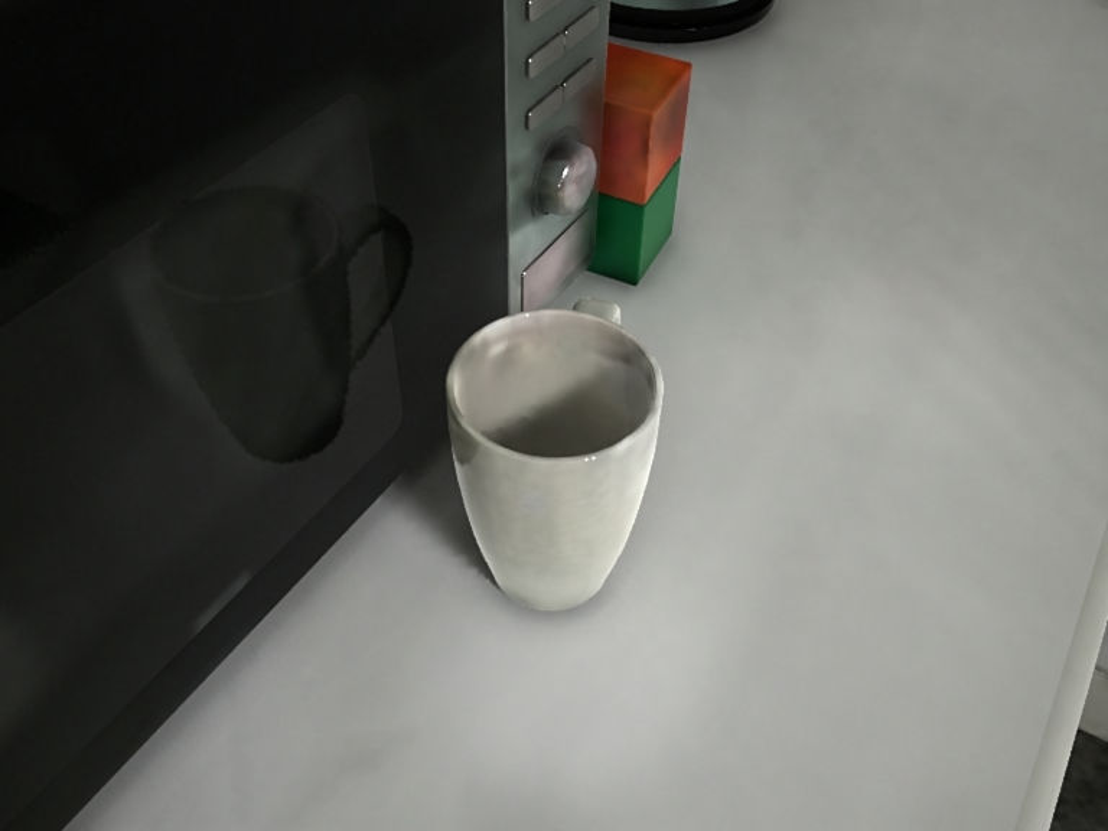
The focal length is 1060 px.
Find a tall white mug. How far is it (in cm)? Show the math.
Pixel: (550, 440)
Endpoints: (531, 310), (598, 589)
Size in the image = sqrt((598 - 531)^2 + (589 - 310)^2) = 287 px
True size: about 10.7 cm
Depth = focal length * true size / size in the image = 1060 * 10.7 / 287 = 39.5 cm
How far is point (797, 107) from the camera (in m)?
0.653
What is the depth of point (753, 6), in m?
0.714
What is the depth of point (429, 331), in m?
0.400
